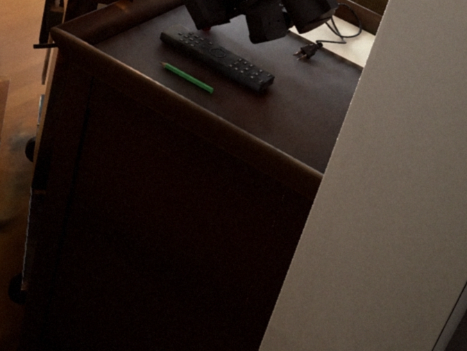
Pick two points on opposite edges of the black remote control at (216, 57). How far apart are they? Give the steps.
True span ≈ 17.2 cm
Endpoints: (165, 29), (268, 86)
Span in the image = √((268 − 165)² + (86 − 29)²) = 118 px
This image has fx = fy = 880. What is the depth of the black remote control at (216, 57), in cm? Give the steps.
Depth = focal length × true span ÷ span in the image = 880 × 17.2 ÷ 118 = 128.3 cm
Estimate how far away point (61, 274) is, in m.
1.34
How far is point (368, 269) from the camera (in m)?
0.80
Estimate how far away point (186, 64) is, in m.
1.21
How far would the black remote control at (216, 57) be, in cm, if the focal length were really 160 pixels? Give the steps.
Depth = focal length × true span ÷ span in the image = 160 × 17.2 ÷ 118 = 23.3 cm
